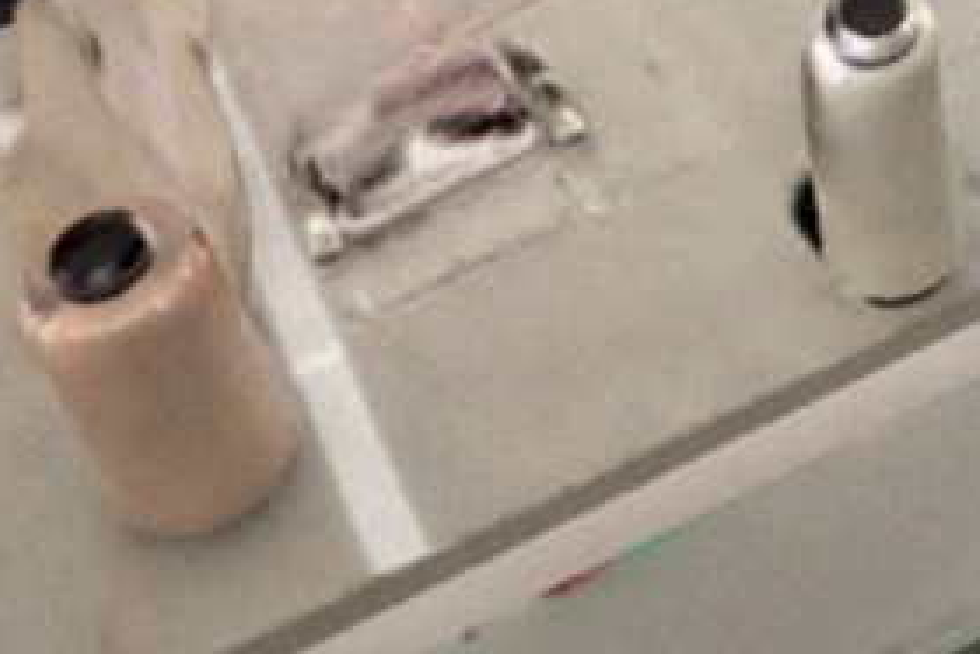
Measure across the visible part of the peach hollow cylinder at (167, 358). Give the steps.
Real span ≈ 5.6 cm
Edges: (66, 410), (248, 318)
Span in pixels = √((248 − 66)² + (410 − 318)²) = 204 px
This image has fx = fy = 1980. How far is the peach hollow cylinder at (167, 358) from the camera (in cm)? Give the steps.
Distance = focal length × real span ÷ span in pixels = 1980 × 5.6 ÷ 204 = 54.4 cm
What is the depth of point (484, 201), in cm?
67.1
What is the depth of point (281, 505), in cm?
60.4
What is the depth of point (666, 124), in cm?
68.5
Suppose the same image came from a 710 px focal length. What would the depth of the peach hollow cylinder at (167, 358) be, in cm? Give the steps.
Distance = focal length × real span ÷ span in pixels = 710 × 5.6 ÷ 204 = 19.5 cm
